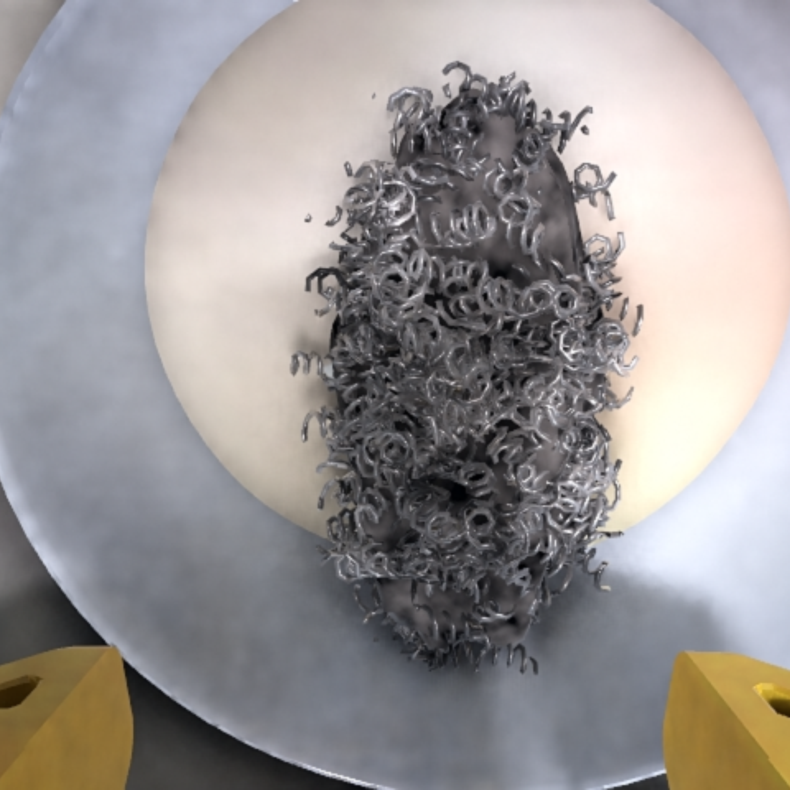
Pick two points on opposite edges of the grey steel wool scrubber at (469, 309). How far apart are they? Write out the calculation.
True size ≈ 9.6 cm
Endpoints: (436, 661), (491, 82)
Apparent size = sqrt((491 - 436)^2 + (661 - 82)^2) = 582 px
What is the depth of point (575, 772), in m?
0.156
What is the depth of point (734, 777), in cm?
8.0
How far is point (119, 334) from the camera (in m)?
0.165
